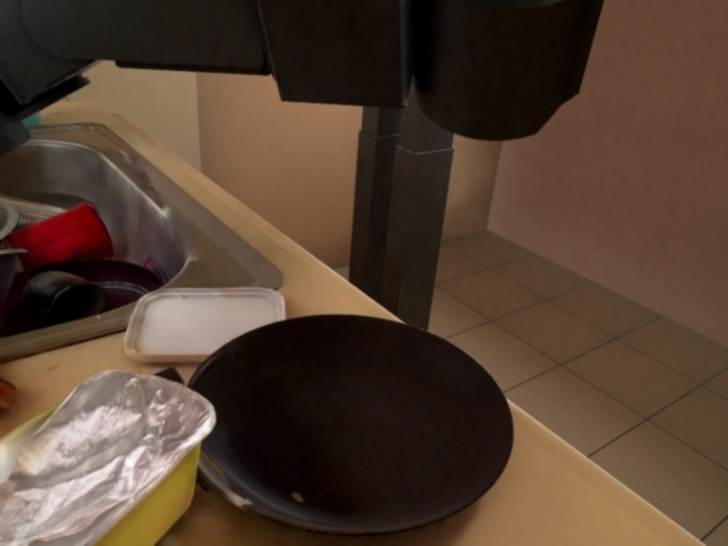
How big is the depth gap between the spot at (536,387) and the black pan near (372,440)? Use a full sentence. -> Depth-wise, the spot at (536,387) exceeds the black pan near (372,440) by 60.8 inches.
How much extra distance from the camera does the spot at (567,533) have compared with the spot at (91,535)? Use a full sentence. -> Relative to the camera, the spot at (567,533) is deeper than the spot at (91,535) by 3.4 inches.
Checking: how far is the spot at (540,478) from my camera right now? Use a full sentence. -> The range from the camera to the spot at (540,478) is 14.2 inches.
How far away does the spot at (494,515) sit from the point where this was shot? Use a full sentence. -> The spot at (494,515) sits 13.1 inches from the camera.
